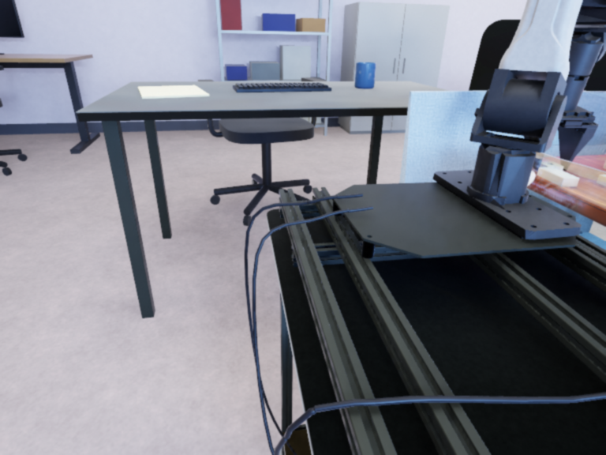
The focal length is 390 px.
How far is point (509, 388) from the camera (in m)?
0.31
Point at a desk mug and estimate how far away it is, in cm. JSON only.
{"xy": [364, 80], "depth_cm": 154.4}
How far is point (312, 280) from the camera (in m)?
0.37
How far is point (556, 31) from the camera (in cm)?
40.8
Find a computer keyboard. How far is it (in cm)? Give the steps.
Location: (300, 86)
Opposite edges: (232, 87), (329, 86)
Size in pixels = sqrt((329 - 232)^2 + (87 - 86)^2) = 97 px
Actual size: about 36.3 cm
Distance from the camera = focal length * actual size / size in pixels = 390 * 36.3 / 97 = 145.9 cm
